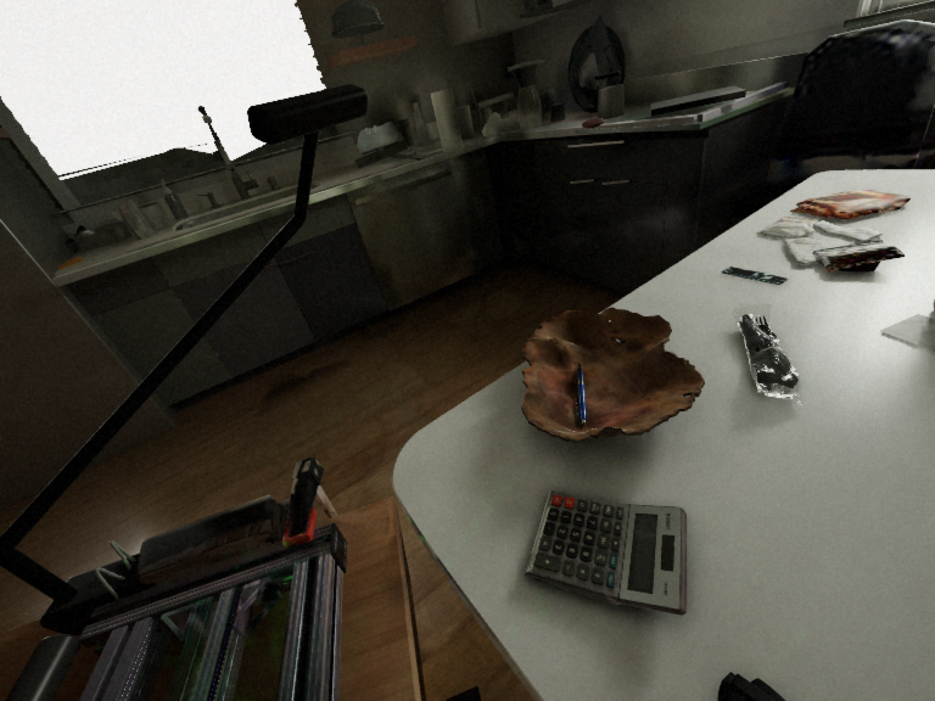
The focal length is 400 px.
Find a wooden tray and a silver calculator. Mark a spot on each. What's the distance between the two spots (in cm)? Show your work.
Wooden tray: at (628, 377), depth: about 60.3 cm
Silver calculator: at (603, 537), depth: about 41.2 cm
Offset in the image plane: about 18.2 cm
Depth offset = 60.3 - 41.2 = 19.1 cm
Distance = sqrt(offset in the image plane^2 + depth offset^2) = sqrt(18.2^2 + 19.1^2) = 26.4 cm
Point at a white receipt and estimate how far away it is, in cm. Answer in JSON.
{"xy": [911, 326], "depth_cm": 58.6}
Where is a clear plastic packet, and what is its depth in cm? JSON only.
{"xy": [751, 324], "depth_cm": 63.9}
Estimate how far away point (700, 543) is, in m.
0.405
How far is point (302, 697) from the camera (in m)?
0.329
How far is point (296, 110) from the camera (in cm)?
44.3
